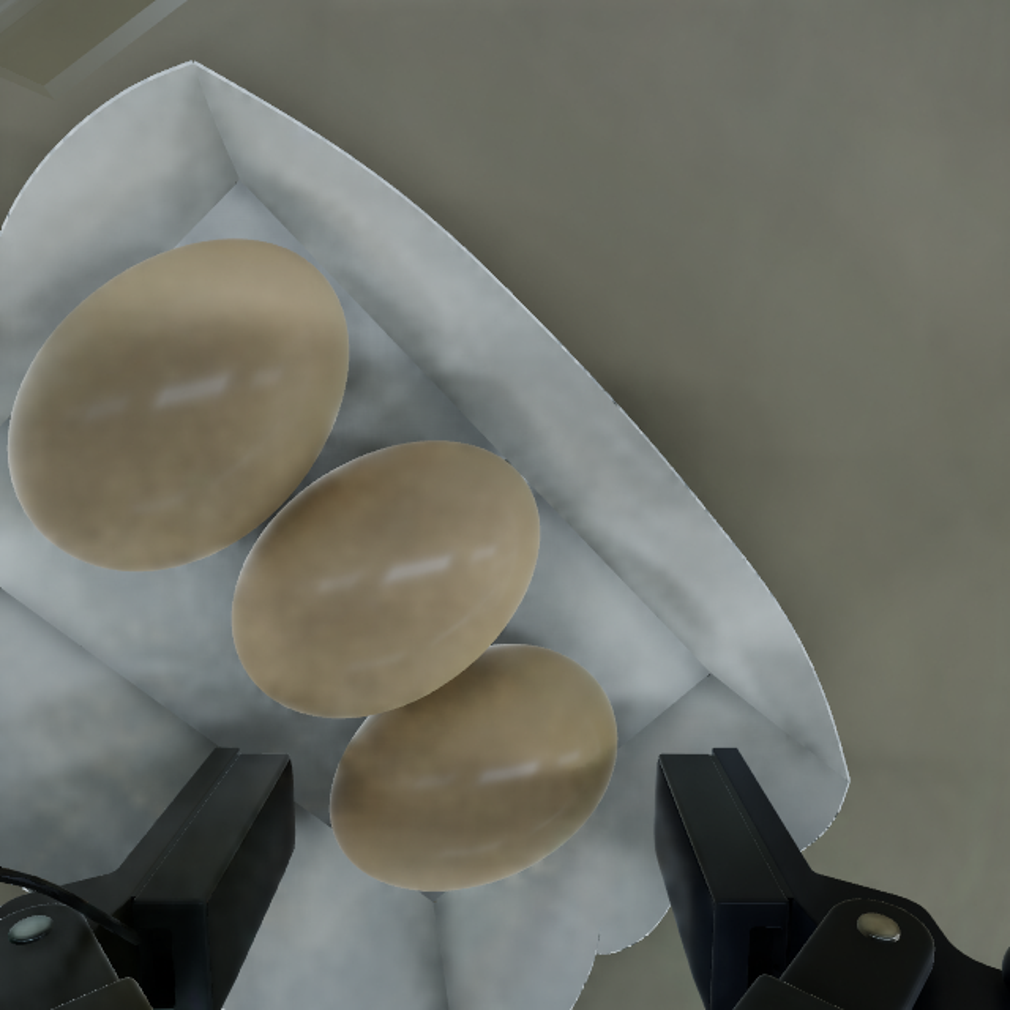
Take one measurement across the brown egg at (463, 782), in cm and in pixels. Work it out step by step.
Actual size ≈ 5.6 cm
Endpoints: (344, 852), (608, 699)
Size in pixels = √((608 - 344)² + (852 - 699)²) = 305 px
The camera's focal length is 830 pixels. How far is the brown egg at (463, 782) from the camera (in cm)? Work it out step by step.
Depth = focal length · actual size / size in pixels = 830 · 5.6 / 305 = 15.2 cm
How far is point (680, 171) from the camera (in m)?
0.15
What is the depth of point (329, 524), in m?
0.13
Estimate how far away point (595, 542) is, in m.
0.17
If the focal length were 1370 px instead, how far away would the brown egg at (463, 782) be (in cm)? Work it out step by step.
Depth = focal length · actual size / size in pixels = 1370 · 5.6 / 305 = 25.2 cm
